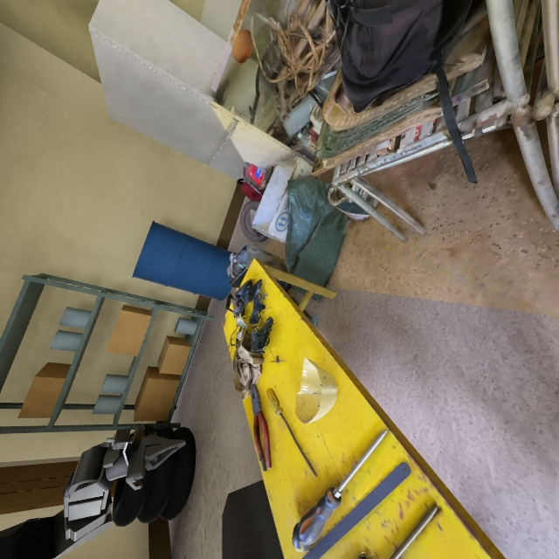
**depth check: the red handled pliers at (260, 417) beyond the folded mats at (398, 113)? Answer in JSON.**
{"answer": true}

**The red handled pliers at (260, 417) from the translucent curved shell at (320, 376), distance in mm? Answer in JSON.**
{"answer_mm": 267}

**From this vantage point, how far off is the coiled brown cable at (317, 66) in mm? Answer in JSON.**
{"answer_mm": 1017}

